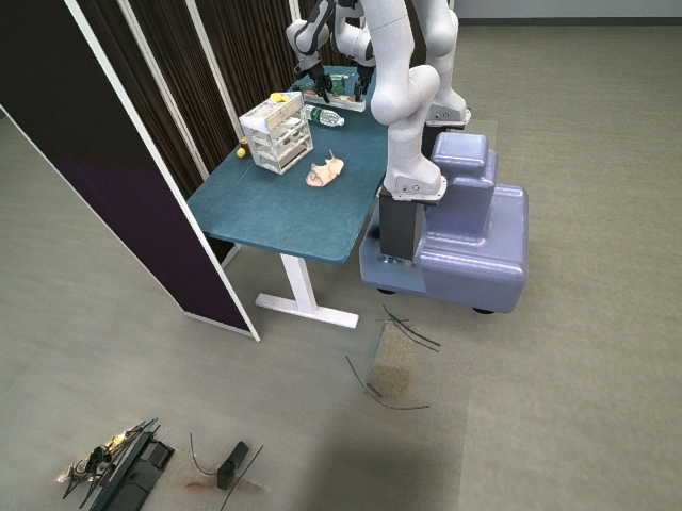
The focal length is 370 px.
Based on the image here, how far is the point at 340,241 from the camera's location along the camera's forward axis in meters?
1.200

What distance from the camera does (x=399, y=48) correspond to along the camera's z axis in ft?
3.244

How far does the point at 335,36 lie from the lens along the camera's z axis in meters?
1.369

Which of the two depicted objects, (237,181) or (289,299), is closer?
(237,181)

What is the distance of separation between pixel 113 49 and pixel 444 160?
1.271 metres

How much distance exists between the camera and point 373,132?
1610mm

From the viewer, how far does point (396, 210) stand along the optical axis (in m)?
1.367

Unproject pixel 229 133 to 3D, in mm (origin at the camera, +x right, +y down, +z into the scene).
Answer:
(-638, -699, 2113)

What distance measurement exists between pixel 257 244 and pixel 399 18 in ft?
2.536

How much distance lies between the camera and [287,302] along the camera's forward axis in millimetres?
1915

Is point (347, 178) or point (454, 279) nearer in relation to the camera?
point (347, 178)

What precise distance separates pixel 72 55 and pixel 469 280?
4.810 ft

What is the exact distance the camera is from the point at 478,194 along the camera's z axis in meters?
1.427

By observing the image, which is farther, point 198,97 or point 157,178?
point 198,97

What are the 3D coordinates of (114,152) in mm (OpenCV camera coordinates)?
(-674, -306, 1098)

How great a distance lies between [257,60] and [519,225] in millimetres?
1605

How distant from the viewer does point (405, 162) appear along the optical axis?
47.99 inches
